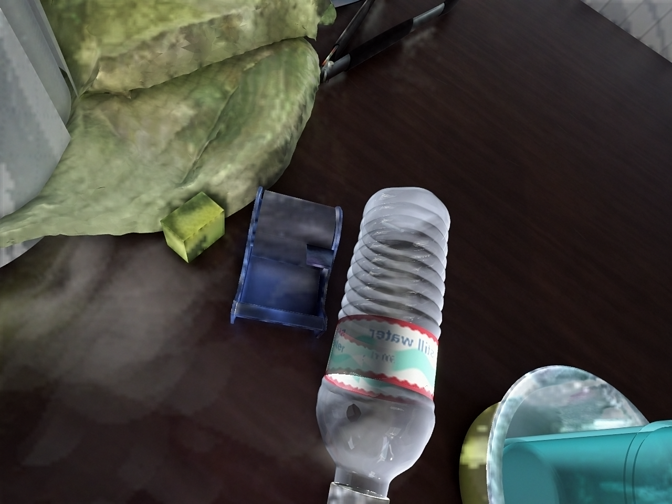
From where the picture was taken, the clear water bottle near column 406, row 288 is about 19.8 cm away.
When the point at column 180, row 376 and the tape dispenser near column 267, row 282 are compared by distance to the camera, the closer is the point at column 180, row 376.
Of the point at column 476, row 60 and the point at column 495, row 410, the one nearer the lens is the point at column 495, row 410.
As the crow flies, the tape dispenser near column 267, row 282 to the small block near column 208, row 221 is 5.6 cm.
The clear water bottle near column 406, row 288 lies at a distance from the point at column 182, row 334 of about 13.7 cm.
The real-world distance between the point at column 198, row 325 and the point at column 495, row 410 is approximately 19.0 cm.
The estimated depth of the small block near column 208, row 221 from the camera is 21.4 cm.
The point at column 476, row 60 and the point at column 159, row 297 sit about 45.6 cm from each other.
